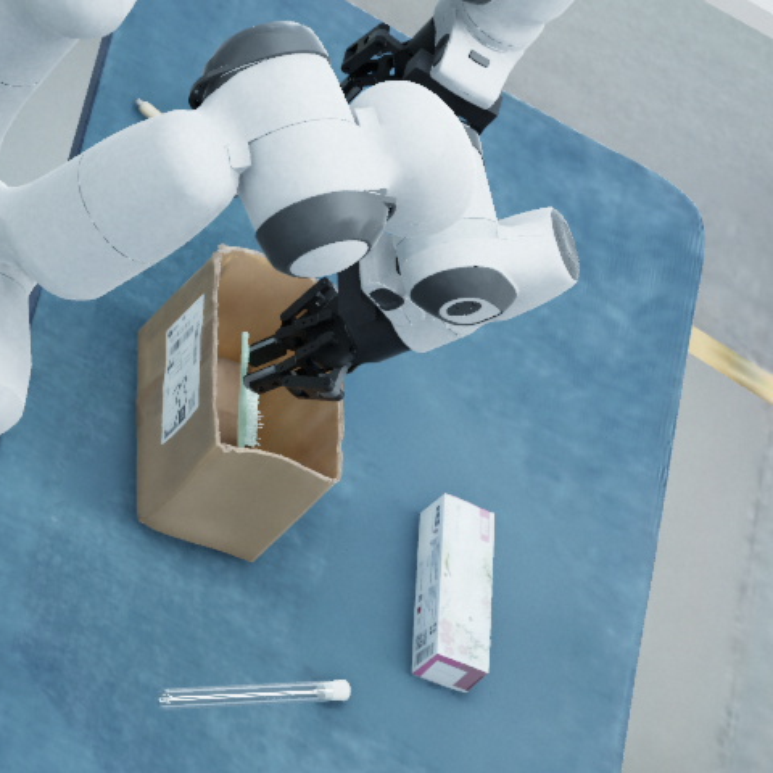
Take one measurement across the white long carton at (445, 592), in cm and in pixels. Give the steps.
Actual span ≈ 7.4 cm
Opposite edges: (415, 591), (491, 594)
Span in the image = sqrt((491 - 415)^2 + (594 - 591)^2) = 76 px
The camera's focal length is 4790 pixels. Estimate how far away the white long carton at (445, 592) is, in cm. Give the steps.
Depth = focal length * actual span / span in the image = 4790 * 7.4 / 76 = 466.4 cm
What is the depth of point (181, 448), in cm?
449.0
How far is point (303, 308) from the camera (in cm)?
450.6
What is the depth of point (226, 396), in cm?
466.4
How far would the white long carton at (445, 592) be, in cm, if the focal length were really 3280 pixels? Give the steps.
Depth = focal length * actual span / span in the image = 3280 * 7.4 / 76 = 319.4 cm
